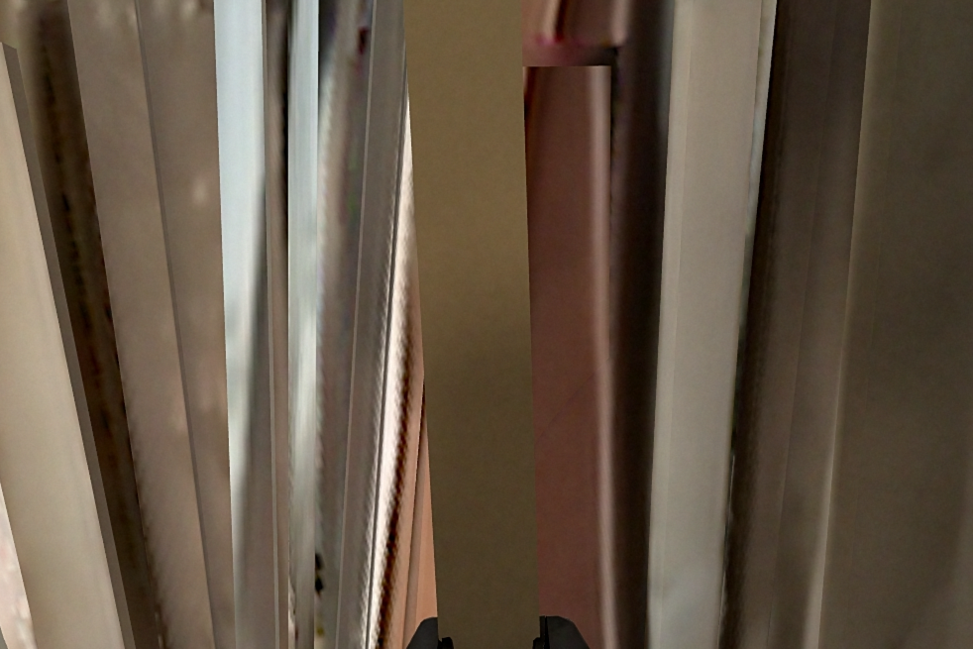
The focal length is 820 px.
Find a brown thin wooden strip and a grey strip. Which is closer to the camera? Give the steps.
Brown thin wooden strip: pixel (492, 267), depth ≈ 8.1 cm
Grey strip: pixel (702, 53), depth ≈ 20.0 cm
Depths: 8.1 < 20.0
Closer: brown thin wooden strip
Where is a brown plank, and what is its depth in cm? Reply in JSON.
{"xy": [909, 507], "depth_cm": 20.4}
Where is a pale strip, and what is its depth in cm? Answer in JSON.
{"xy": [10, 365], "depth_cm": 19.0}
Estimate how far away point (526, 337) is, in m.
0.082
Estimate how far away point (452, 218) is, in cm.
8.0
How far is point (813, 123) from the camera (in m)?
0.208
